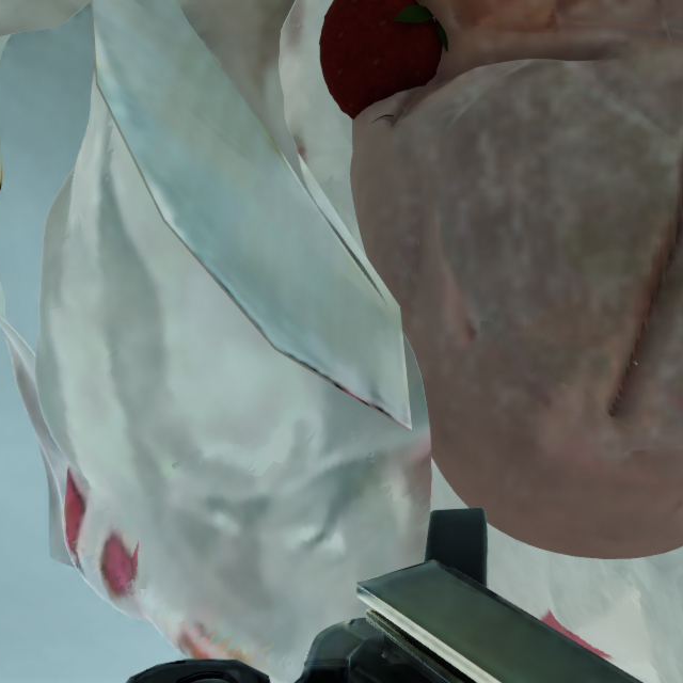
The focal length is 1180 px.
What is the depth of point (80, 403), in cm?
23.0
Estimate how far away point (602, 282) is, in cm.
23.6
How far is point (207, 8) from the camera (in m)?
0.223
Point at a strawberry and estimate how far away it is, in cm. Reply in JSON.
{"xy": [394, 57], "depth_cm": 31.8}
